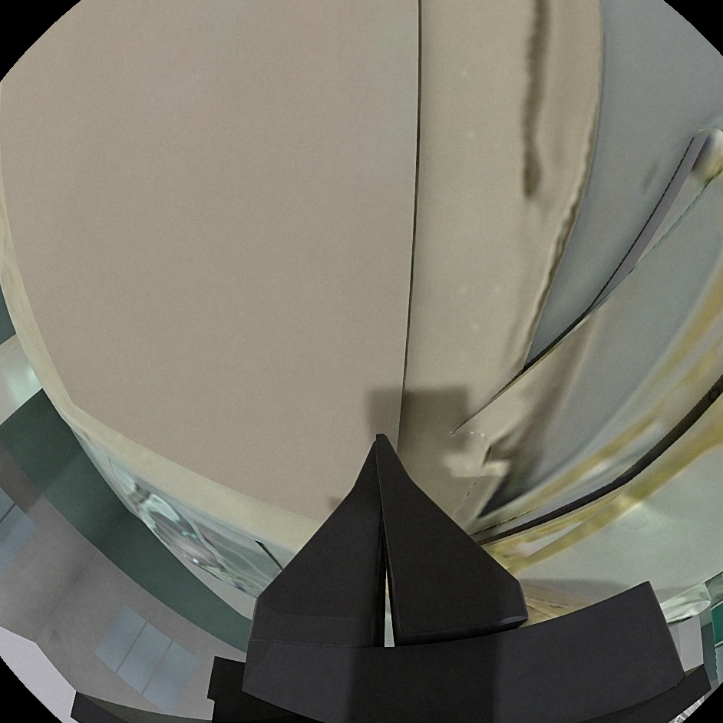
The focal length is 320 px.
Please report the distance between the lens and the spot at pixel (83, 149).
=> Close to 11 cm.
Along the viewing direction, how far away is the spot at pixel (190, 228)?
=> I'd say 12 cm.
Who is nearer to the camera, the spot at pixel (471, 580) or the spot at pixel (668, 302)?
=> The spot at pixel (471, 580) is closer to the camera.
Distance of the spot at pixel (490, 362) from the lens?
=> The camera is 13 cm from the spot at pixel (490, 362).
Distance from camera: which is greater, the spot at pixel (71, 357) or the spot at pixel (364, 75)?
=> Farther: the spot at pixel (71, 357)
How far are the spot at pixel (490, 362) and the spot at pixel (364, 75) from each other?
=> Roughly 11 cm in a straight line.
